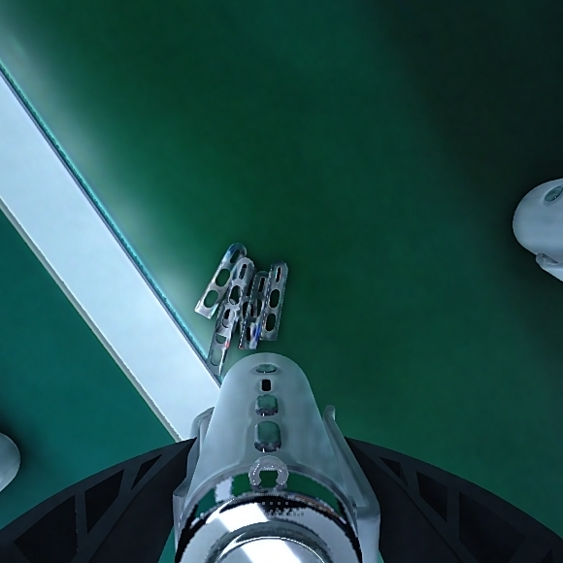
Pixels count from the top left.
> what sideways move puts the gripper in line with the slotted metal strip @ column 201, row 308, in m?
left 0.037
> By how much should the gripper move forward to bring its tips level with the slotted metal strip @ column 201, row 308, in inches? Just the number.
2.7
